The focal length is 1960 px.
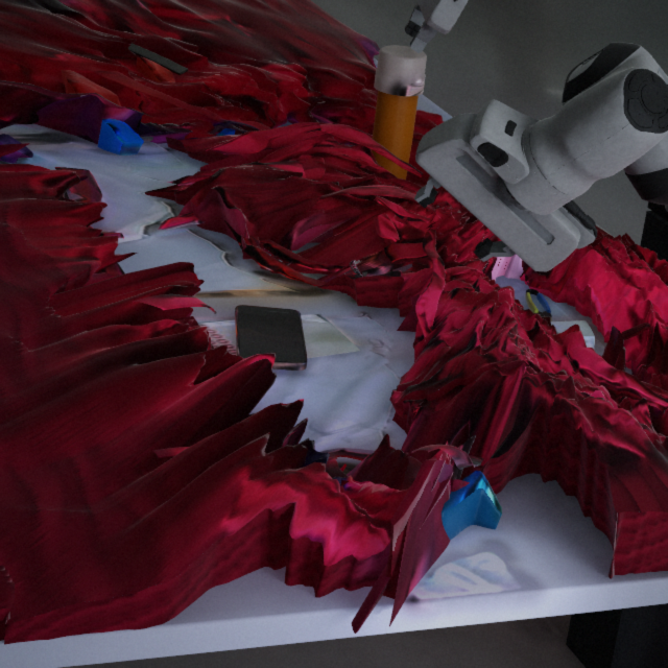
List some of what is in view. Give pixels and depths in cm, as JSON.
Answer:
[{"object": "blue block", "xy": [121, 143], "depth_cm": 283.7}]

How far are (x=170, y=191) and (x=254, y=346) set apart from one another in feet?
1.719

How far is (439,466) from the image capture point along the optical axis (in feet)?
5.943

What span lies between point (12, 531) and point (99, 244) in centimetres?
72.4

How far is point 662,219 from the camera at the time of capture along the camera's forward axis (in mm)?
2875

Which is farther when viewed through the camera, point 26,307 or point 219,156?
point 219,156

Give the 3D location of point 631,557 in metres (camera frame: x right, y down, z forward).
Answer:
(0.280, 0.211, 1.839)

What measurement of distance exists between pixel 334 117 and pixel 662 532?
141.6 centimetres

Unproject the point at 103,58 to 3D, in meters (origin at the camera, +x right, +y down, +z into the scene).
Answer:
(-0.368, -0.440, 3.129)

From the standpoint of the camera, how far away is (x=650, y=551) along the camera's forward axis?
72.53 inches

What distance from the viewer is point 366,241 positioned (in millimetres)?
2488

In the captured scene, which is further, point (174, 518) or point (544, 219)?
point (544, 219)

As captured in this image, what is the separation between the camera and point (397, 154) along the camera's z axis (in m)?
2.802

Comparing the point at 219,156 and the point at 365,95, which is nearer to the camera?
the point at 219,156

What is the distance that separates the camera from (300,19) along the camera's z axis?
140.45 inches

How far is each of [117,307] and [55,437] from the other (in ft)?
1.025

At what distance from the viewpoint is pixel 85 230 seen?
95.87 inches

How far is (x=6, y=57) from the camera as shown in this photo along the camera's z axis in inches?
120.83
